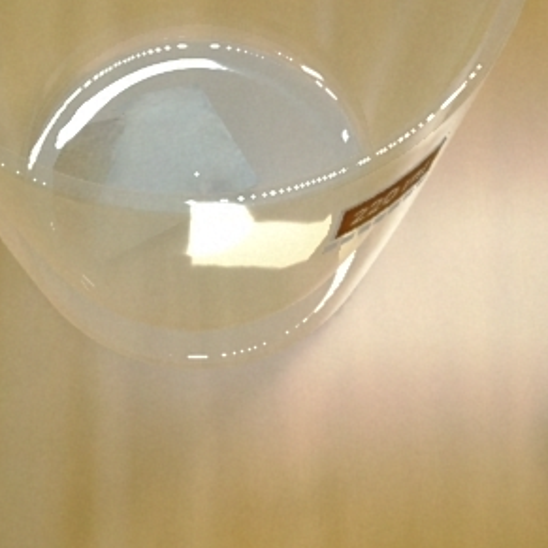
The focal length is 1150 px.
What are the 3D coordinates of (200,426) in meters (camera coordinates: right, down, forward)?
(-0.012, 0.025, 0.185)

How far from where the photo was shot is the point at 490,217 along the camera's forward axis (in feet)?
0.652

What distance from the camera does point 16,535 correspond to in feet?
0.584

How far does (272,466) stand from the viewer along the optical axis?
0.183 m

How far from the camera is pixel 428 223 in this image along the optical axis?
0.649 feet

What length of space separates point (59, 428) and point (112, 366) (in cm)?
1.3

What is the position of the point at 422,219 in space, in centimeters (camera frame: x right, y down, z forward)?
(2.5, -0.9, 19.8)

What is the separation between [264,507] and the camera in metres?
0.181

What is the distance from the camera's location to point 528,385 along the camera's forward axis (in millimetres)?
190

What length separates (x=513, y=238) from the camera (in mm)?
198

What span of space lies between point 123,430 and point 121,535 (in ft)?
0.055

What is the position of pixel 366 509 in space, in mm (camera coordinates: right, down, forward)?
(15, 37, 182)

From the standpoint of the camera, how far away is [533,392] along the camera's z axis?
189 millimetres

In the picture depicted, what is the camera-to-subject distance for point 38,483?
181 mm

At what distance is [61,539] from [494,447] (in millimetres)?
70

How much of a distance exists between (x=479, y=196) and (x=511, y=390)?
34 mm
